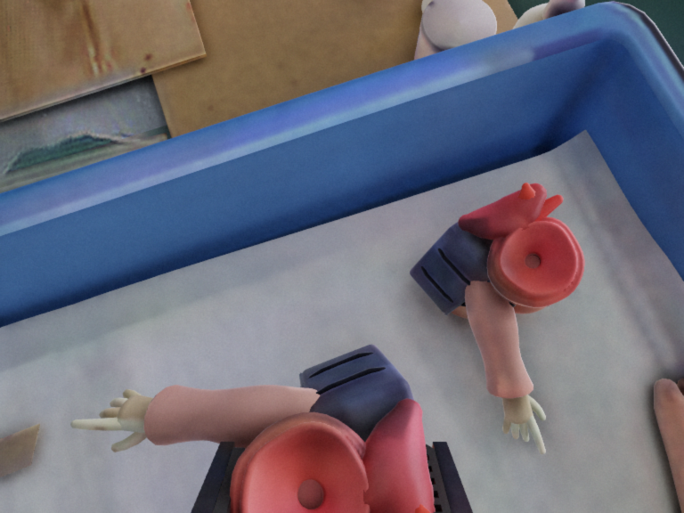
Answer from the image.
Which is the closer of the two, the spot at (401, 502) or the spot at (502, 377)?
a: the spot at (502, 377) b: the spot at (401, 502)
b
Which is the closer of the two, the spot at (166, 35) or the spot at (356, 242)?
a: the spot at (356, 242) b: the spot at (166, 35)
a
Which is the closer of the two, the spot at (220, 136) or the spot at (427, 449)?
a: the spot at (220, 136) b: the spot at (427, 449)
b
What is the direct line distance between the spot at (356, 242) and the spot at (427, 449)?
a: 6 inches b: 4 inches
a
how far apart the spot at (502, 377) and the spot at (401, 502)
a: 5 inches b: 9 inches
a
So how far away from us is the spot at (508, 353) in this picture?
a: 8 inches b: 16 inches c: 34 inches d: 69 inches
a
